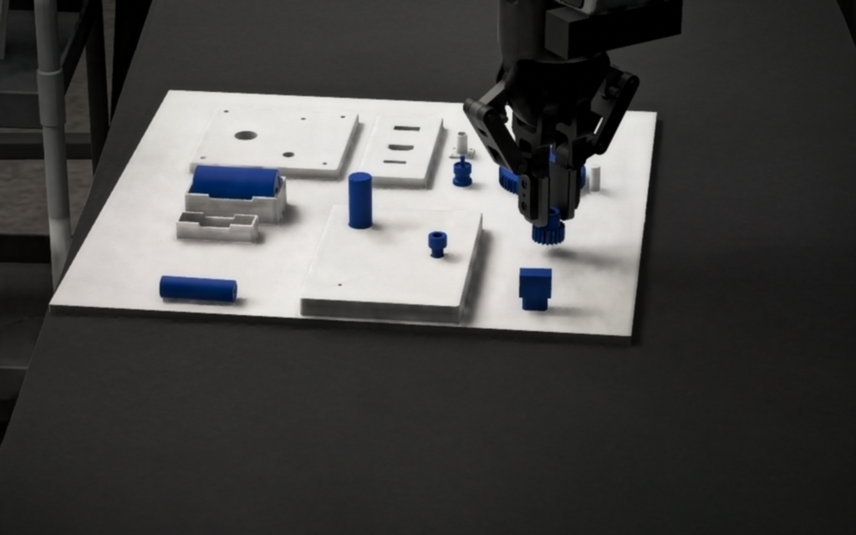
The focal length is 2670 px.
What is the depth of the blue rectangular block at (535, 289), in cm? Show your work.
Actual size ~ 2.8 cm
Edge pixels: (535, 268), (535, 310)
Size in pixels = 310 - 268 = 42 px
Distance = focal length * actual size / size in pixels = 2670 * 2.8 / 42 = 178.0 cm
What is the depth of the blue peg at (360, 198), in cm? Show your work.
Actual size ~ 3.9 cm
Edge pixels: (360, 172), (360, 228)
Size in pixels = 228 - 172 = 56 px
Distance = focal length * actual size / size in pixels = 2670 * 3.9 / 56 = 185.9 cm
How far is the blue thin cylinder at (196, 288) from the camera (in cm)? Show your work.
Actual size ~ 5.1 cm
Edge pixels: (159, 286), (237, 291)
Size in pixels = sqrt((237 - 159)**2 + (291 - 286)**2) = 78 px
Distance = focal length * actual size / size in pixels = 2670 * 5.1 / 78 = 174.6 cm
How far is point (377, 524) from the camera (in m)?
1.52
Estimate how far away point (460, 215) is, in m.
1.85
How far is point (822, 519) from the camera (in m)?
1.52
